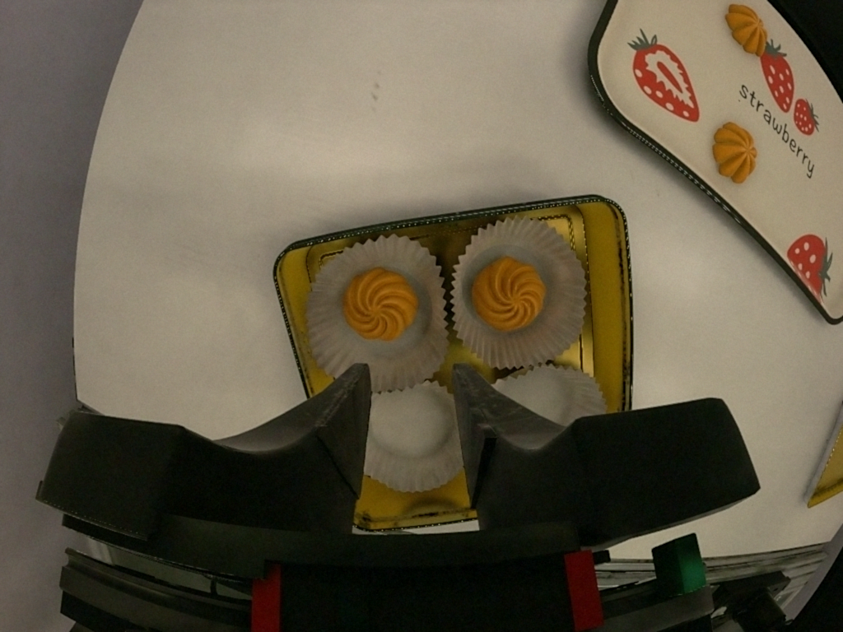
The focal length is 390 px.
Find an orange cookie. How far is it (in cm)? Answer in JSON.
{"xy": [510, 309], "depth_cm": 21.1}
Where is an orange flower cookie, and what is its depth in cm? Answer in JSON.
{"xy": [735, 145], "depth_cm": 18.6}
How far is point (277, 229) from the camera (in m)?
0.222
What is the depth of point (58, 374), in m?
0.267
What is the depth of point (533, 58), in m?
0.196
